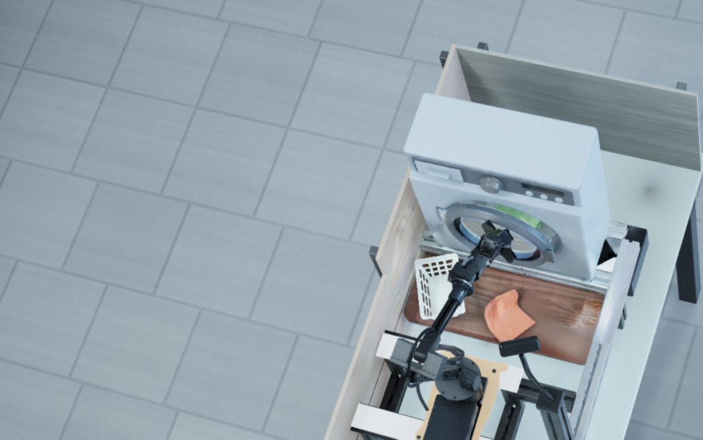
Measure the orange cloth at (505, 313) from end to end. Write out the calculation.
Physical size ≈ 10.3 cm
Edge pixels: (495, 297), (518, 335)
Apparent size = √((518 - 495)² + (335 - 297)²) = 44 px
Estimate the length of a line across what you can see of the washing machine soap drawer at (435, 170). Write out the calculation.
Physical size ≈ 10.1 cm
Edge pixels: (416, 166), (461, 176)
Apparent size = √((461 - 416)² + (176 - 166)²) = 46 px
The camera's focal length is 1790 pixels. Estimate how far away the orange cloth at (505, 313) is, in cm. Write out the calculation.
Distance from the camera = focal length × physical size / apparent size = 1790 × 10.3 / 44 = 419.0 cm
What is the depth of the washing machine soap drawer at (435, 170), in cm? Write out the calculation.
Distance from the camera = focal length × physical size / apparent size = 1790 × 10.1 / 46 = 393.0 cm
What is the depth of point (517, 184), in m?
3.667
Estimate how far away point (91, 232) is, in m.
5.334
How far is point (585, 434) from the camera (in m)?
3.860
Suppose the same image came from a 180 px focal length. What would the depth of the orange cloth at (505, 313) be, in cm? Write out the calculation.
Distance from the camera = focal length × physical size / apparent size = 180 × 10.3 / 44 = 42.1 cm
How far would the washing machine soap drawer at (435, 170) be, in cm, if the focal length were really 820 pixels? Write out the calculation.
Distance from the camera = focal length × physical size / apparent size = 820 × 10.1 / 46 = 180.0 cm
